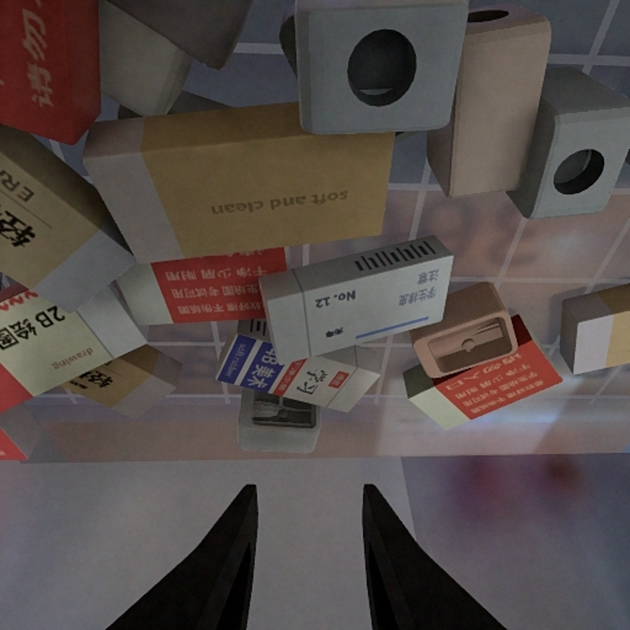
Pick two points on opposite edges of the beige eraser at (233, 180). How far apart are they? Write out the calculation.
Physical size ≈ 5.1 cm
Opposite edges: (99, 194), (391, 165)
Apparent size = √((391 - 99)² + (194 - 165)²) = 293 px
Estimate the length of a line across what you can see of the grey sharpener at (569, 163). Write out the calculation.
Physical size ≈ 2.5 cm
Opposite edges: (552, 217), (596, 80)
Apparent size = √((596 - 552)² + (217 - 80)²) = 144 px
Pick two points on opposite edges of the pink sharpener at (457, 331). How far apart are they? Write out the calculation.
Physical size ≈ 2.8 cm
Opposite edges: (412, 346), (509, 314)
Apparent size = √((509 - 412)² + (346 - 314)²) = 102 px
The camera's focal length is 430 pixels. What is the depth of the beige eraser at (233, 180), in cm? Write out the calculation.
Distance = focal length · physical size / apparent size = 430 · 5.1 / 293 = 7.5 cm
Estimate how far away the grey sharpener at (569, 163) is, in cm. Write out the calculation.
Distance = focal length · physical size / apparent size = 430 · 2.5 / 144 = 7.5 cm
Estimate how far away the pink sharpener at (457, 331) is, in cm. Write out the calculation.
Distance = focal length · physical size / apparent size = 430 · 2.8 / 102 = 11.8 cm
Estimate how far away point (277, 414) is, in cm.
15.1
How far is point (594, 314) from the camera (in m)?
0.125
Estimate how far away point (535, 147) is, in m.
0.077
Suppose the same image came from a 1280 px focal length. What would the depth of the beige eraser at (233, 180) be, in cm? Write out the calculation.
Distance = focal length · physical size / apparent size = 1280 · 5.1 / 293 = 22.3 cm
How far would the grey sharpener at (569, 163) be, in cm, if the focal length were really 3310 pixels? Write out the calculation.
Distance = focal length · physical size / apparent size = 3310 · 2.5 / 144 = 57.5 cm
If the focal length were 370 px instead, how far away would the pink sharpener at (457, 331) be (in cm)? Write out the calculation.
Distance = focal length · physical size / apparent size = 370 · 2.8 / 102 = 10.2 cm
